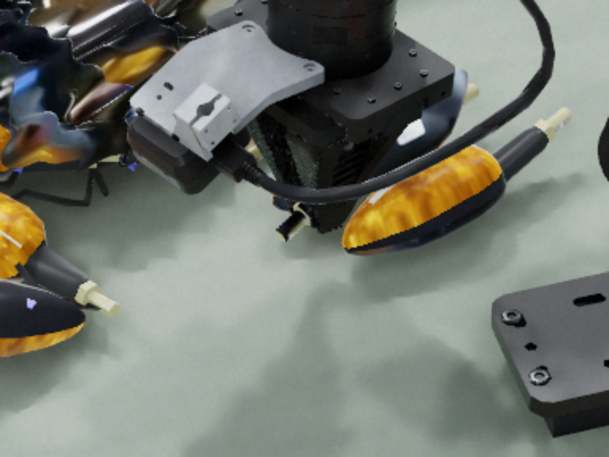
**Is distance camera to pixel (416, 183) smaller than 260 centimeters? Answer in JSON.**
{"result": true}

**what is distance of pixel (259, 53) to the camera
Report lengths in centimetres. Answer in JSON.**
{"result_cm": 109.9}

**Let me know the depth of pixel (367, 205). Report lengths in centimetres. Answer in JSON.**
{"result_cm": 119.5}

**Find the depth of pixel (317, 35). Report lengths in centimetres. Answer in JSON.**
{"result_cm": 108.6}

**What's the camera's distance to pixel (214, 57)? Report lengths in centimetres. Answer in JSON.**
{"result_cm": 109.5}

